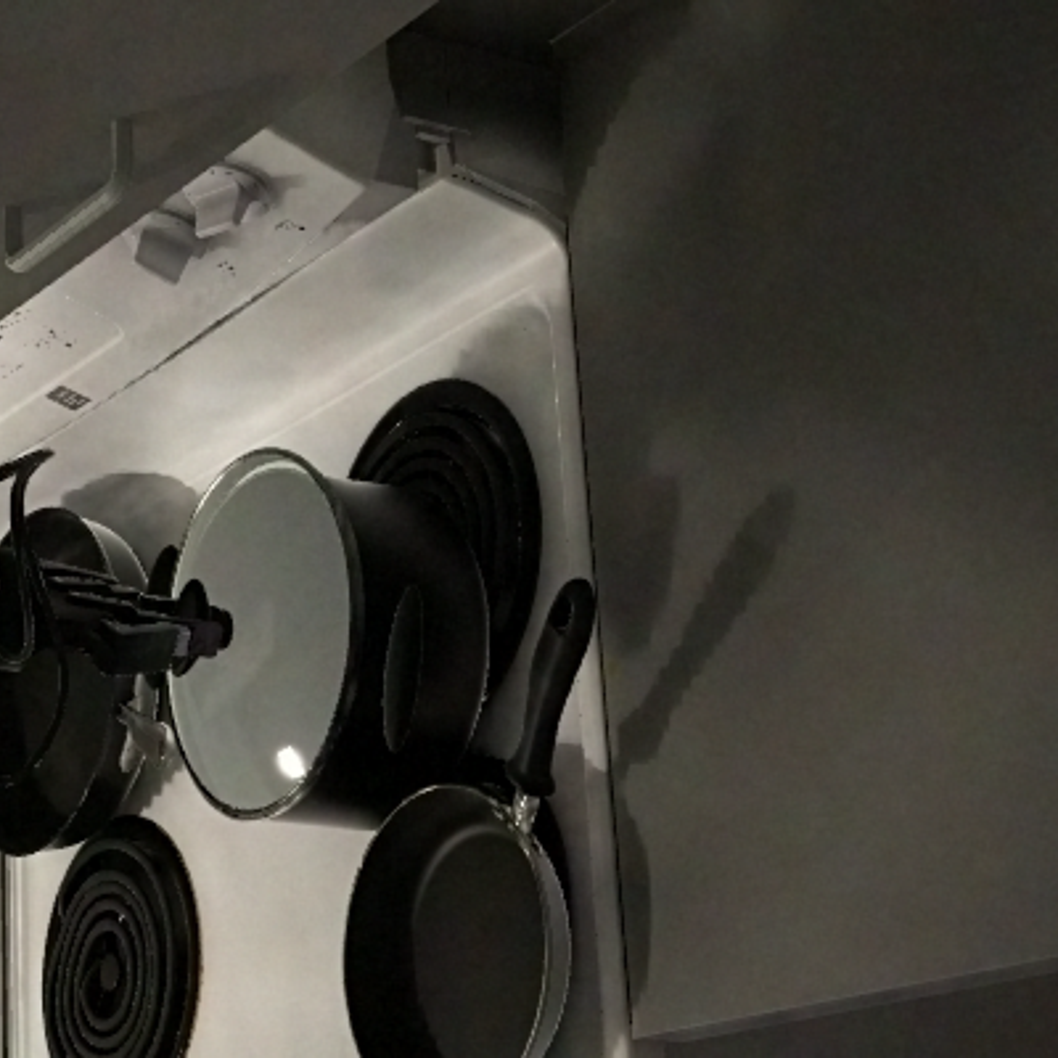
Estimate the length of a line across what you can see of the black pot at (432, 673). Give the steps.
Real span ~ 21.7 cm
Edges: (301, 824), (443, 508)
Apparent span = sqrt((443 - 301)**2 + (824 - 508)**2) = 346 px
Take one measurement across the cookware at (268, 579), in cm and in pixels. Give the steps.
Real span ~ 23.1 cm
Edges: (254, 816), (276, 447)
Apparent span = sqrt((276 - 254)**2 + (816 - 447)**2) = 370 px
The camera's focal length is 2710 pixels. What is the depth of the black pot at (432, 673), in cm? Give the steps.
Distance = focal length * real span / apparent span = 2710 * 21.7 / 346 = 170.0 cm
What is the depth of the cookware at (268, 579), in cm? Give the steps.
Distance = focal length * real span / apparent span = 2710 * 23.1 / 370 = 169.2 cm
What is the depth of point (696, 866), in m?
1.51
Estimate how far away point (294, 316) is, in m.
1.83
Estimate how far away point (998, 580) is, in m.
1.35
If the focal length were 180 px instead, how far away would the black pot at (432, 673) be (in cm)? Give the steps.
Distance = focal length * real span / apparent span = 180 * 21.7 / 346 = 11.3 cm
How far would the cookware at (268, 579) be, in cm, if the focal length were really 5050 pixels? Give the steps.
Distance = focal length * real span / apparent span = 5050 * 23.1 / 370 = 315.3 cm
